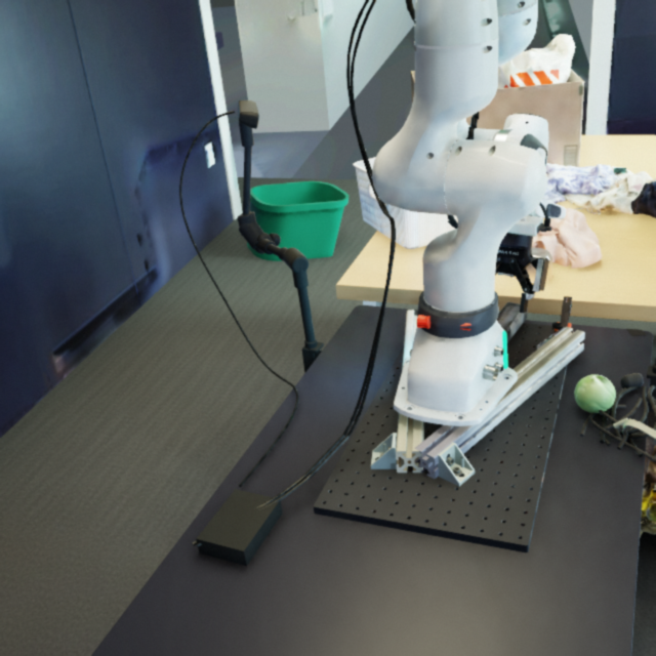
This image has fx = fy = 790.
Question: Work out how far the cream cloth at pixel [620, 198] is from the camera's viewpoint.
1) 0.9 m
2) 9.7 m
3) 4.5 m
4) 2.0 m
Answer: 4

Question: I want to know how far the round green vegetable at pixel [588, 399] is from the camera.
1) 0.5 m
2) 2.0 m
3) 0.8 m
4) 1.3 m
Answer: 4

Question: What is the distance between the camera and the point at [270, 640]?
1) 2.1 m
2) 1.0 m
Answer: 2

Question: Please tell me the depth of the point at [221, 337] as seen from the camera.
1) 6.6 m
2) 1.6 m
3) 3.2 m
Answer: 3

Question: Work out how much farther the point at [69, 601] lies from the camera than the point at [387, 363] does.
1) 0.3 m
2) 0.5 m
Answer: 2

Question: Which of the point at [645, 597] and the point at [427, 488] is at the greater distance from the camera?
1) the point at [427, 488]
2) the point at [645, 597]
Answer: 2

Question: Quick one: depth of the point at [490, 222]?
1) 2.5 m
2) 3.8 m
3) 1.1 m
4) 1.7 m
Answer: 3

